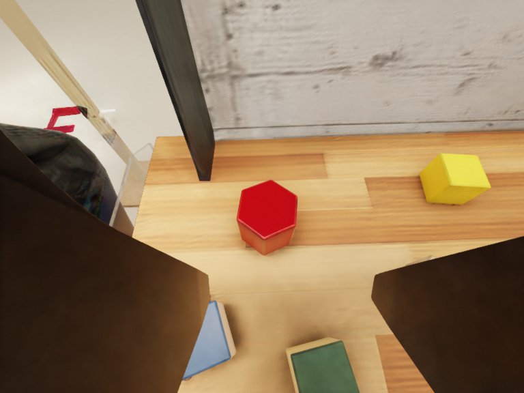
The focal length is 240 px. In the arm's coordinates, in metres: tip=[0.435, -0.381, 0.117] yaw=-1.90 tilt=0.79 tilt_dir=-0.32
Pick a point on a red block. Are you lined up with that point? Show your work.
Red block: pixel (257, 220)
Spot straight below the gripper: (279, 300)
Gap right in the image ≈ -0.015 m
Gap up in the image ≈ 0.043 m
Image right, in the arm's axes = (cos(yaw), sin(yaw)) = (cos(-1.90), sin(-1.90)) = (-0.323, -0.946)
Image up, in the arm's axes = (-sin(yaw), cos(yaw)) = (0.946, -0.323)
Move = gap right × image right + gap up × image up = -0.015 × (-0.323, -0.946) + 0.043 × (0.946, -0.323) = (0.046, 0.000) m
Goal = tip + move = (0.435, -0.381) + (0.046, 0.000) = (0.481, -0.381) m
Distance to move = √(0.046² + 0.000²) = 0.046 m
Lined up (within 0.02 m)? 0.046 ≥ 0.02, so no
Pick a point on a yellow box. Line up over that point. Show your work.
Yellow box: pixel (445, 184)
Spot straight below the gripper: (279, 300)
Gap right in the image ≈ 0.124 m
Gap up in the image ≈ 0.078 m
Image right, in the arm's axes = (cos(yaw), sin(yaw)) = (cos(-1.90), sin(-1.90)) = (-0.323, -0.946)
Image up, in the arm's axes = (-sin(yaw), cos(yaw)) = (0.946, -0.323)
Move = gap right × image right + gap up × image up = 0.124 × (-0.323, -0.946) + 0.078 × (0.946, -0.323) = (0.034, -0.142) m
Goal = tip + move = (0.435, -0.381) + (0.034, -0.142) = (0.469, -0.523) m
Distance to move = √(0.034² + (-0.142)²) = 0.146 m
Already lined up (within 0.02 m)? 0.146 ≥ 0.02, so no
